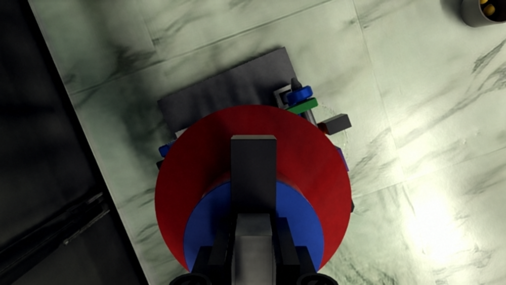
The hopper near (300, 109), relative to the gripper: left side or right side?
right
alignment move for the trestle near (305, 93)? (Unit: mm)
right 53, up 72
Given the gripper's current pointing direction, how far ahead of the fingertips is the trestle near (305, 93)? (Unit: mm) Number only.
186
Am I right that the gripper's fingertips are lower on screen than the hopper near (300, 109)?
yes
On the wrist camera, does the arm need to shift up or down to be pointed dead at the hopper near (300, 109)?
up
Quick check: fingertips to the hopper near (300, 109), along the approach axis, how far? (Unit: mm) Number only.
188
